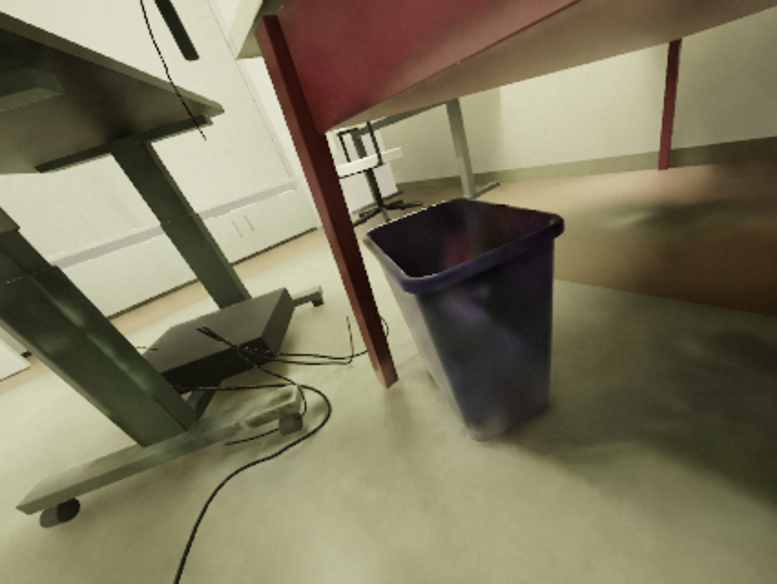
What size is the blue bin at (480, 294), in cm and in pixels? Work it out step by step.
Real span ≈ 47.8 cm
Edges: (448, 200), (550, 403)
Span in the image = √((550 − 448)² + (403 − 200)²) = 227 px
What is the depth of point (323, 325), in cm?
114.6
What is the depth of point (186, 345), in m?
0.906
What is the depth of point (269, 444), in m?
0.707
